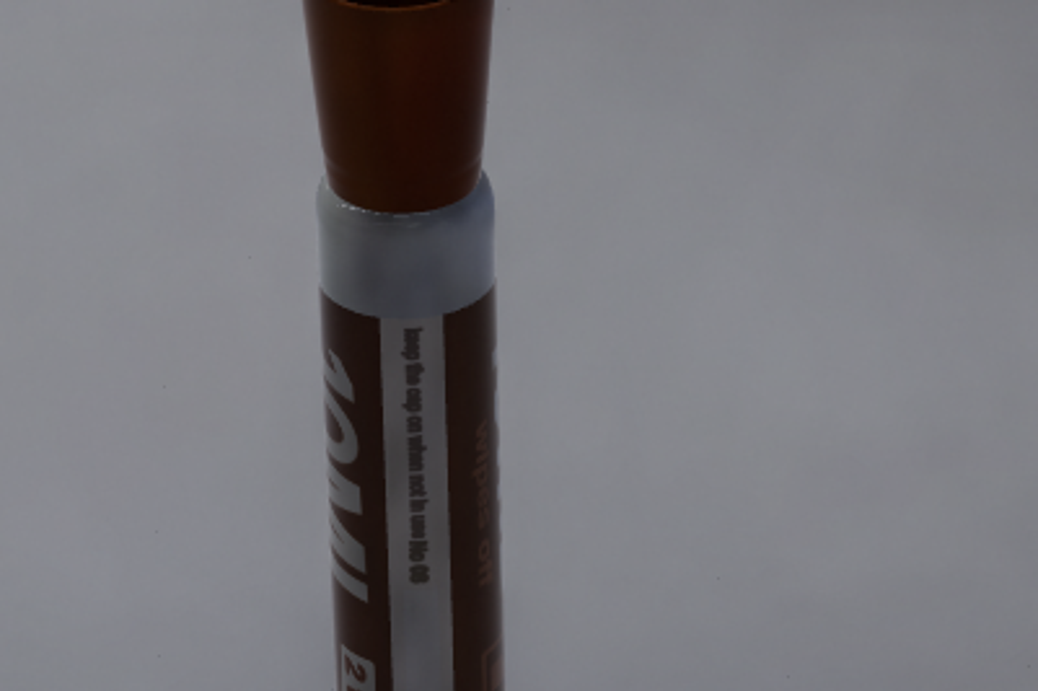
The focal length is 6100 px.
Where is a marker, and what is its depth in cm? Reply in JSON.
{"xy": [405, 482], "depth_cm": 59.4}
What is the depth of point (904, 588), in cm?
69.3
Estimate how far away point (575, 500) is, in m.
0.709
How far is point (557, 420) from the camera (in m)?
0.724
